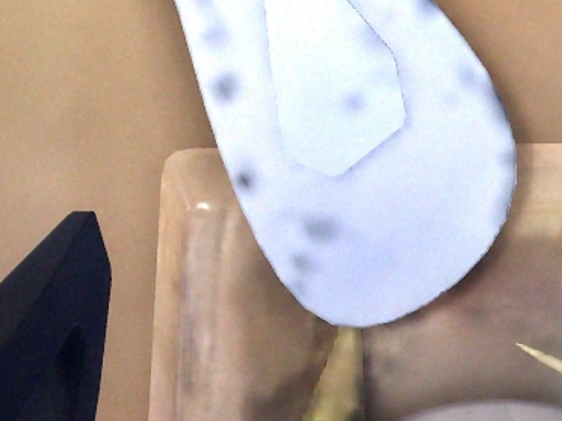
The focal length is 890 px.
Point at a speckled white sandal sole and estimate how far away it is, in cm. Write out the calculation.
Location: (305, 145)
Edges: (207, 113), (456, 28)
Apparent size = sqrt((456 - 207)^2 + (113 - 28)^2) = 263 px
Real size: about 4.4 cm
Distance = focal length * real size / apparent size = 890 * 4.4 / 263 = 14.9 cm
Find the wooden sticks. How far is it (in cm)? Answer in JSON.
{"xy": [541, 356], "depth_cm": 16.3}
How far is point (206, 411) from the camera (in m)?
0.168
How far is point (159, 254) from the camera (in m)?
0.167
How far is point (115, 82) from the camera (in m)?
0.159
